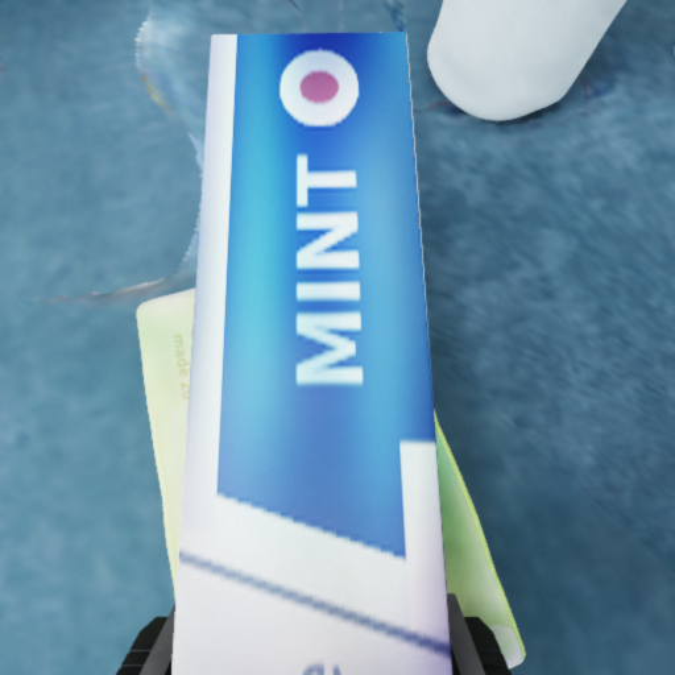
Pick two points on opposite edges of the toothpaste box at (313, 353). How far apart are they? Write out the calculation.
True span: about 5.2 cm
Endpoints: (191, 353), (429, 353)
Span in the image = 429 - 191 = 238 px
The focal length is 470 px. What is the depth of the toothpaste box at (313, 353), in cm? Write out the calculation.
Distance from the camera = focal length * true span / span in the image = 470 * 5.2 / 238 = 10.3 cm
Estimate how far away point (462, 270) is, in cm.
22.3
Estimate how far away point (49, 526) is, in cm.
20.0
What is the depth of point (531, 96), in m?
0.219
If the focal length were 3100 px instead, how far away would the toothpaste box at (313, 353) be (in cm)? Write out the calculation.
Distance from the camera = focal length * true span / span in the image = 3100 * 5.2 / 238 = 67.7 cm
